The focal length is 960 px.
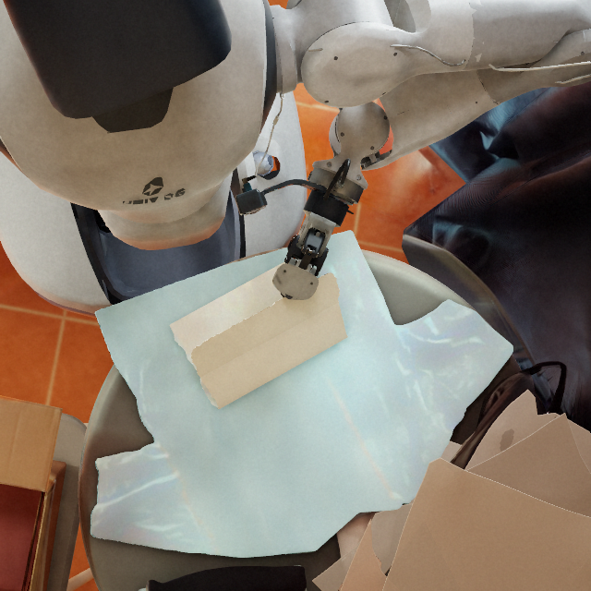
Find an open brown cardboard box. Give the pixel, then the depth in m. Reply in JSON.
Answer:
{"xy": [21, 435], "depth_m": 1.335}

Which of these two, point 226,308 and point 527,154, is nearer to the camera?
point 226,308

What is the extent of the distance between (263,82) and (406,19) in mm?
196

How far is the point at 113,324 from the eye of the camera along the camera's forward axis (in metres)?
1.41

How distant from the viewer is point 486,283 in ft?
7.01

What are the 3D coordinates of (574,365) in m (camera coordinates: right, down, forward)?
(0.469, 0.117, 1.621)

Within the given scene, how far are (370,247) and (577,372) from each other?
693mm

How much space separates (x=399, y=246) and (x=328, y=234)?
3.023 feet

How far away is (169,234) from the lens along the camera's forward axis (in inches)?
55.16

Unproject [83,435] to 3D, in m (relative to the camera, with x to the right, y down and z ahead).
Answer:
(-0.362, 0.239, 1.646)

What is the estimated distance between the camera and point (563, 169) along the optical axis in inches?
64.87

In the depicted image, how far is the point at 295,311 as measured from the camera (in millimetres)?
1365

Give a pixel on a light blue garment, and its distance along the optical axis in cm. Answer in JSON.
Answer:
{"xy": [201, 468], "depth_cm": 140.2}

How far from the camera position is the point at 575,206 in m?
1.65

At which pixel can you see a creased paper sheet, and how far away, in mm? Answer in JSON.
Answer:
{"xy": [290, 330], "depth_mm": 1390}

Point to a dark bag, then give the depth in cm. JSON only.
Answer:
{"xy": [506, 389], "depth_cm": 145.3}

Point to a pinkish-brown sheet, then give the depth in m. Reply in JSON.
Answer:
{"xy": [343, 537], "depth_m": 1.422}

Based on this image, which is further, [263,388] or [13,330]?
[13,330]

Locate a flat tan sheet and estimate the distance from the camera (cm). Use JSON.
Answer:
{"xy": [516, 416], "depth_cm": 144.0}

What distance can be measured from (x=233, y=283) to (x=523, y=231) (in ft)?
2.46

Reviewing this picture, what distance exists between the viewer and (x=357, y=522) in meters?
1.43

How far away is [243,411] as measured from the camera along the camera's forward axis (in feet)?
4.65

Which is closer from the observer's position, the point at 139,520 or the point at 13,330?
the point at 139,520
